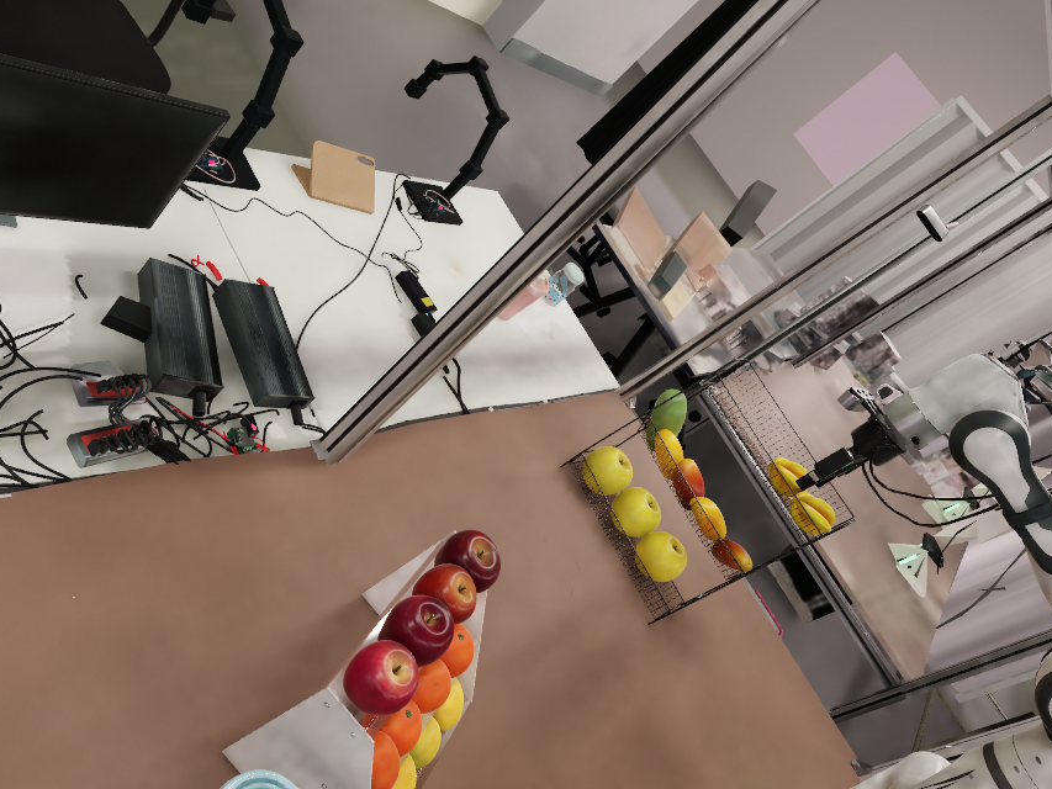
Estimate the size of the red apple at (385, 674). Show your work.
Real size ~ 8.4 cm
Opposite edges: (354, 706), (409, 651)
Size in pixels = sqrt((409 - 354)**2 + (706 - 651)**2) = 78 px
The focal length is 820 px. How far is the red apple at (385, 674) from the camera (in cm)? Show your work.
Distance from the camera = focal length * real size / size in pixels = 820 * 8.4 / 78 = 88.3 cm
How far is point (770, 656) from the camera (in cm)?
209.9
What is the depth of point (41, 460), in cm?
106.8
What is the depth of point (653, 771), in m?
1.536
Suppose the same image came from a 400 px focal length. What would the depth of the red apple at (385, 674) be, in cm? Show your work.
Distance from the camera = focal length * real size / size in pixels = 400 * 8.4 / 78 = 43.1 cm
